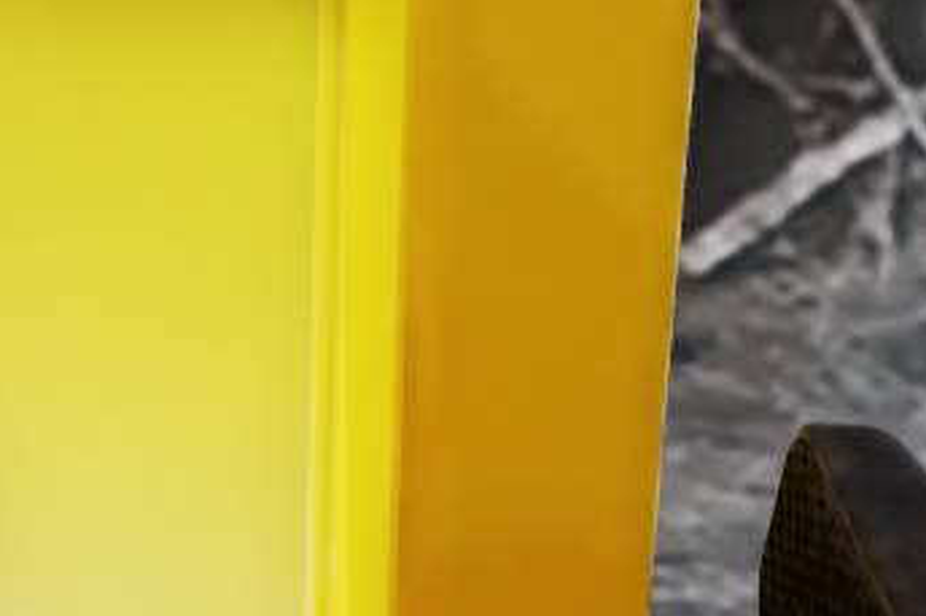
Operator: left or right of the jaws: the surface at (219, 482)
Return JSON.
Robot: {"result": "left"}
Operator: In gripper-forward terms, how far away is the surface at (168, 73) from the tips (cm)? A rough figure will do. Return JSON.
Robot: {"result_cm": 5}
Operator: What's the approach-axis offset to the surface at (219, 482) from the fingertips (cm)? A rough figure will do. Return JSON.
Robot: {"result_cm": 3}
Operator: Which way to the surface at (168, 73) from the tool tip, left or right? Return JSON.
Robot: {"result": "left"}
